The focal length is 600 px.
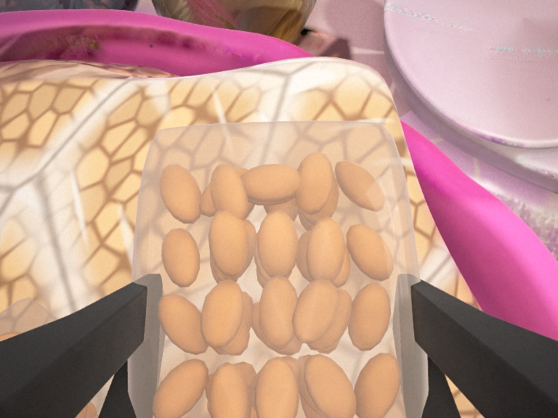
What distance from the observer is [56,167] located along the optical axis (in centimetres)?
19.0

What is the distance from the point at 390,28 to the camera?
1.019ft

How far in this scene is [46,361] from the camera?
0.07 m

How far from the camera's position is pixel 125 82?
19.7 centimetres

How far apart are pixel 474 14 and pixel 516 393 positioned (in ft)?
0.93

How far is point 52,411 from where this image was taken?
0.07 meters

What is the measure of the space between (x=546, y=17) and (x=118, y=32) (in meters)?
0.22

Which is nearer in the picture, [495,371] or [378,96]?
[495,371]

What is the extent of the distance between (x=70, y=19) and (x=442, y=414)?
182mm

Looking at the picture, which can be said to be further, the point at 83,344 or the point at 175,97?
the point at 175,97

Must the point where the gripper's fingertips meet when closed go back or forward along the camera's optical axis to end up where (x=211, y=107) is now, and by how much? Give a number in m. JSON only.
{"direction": "forward", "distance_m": 0.052}

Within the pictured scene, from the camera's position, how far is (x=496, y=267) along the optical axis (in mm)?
201

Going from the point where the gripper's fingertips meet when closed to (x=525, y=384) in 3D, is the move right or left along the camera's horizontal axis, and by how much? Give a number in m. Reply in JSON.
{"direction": "right", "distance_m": 0.027}

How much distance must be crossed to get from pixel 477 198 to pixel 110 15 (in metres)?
0.14

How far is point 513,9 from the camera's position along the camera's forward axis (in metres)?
0.31

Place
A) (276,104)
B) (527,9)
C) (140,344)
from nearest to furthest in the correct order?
(140,344)
(276,104)
(527,9)

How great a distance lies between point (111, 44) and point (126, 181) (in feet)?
0.22

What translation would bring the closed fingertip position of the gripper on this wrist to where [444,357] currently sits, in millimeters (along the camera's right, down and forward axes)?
(26, 4, -35)

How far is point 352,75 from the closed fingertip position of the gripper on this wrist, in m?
0.08

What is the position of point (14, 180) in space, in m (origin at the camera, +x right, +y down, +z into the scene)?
(-0.086, -0.009, 0.194)

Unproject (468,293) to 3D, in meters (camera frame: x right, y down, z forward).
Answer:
(0.062, 0.028, 0.196)

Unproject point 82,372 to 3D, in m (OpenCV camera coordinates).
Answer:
(-0.026, 0.022, 0.080)

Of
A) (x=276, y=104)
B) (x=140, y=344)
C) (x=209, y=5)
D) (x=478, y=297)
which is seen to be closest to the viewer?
(x=140, y=344)

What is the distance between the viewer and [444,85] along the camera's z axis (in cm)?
30.2

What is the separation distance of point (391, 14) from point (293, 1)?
0.05 meters

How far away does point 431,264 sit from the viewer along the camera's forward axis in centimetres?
18.5
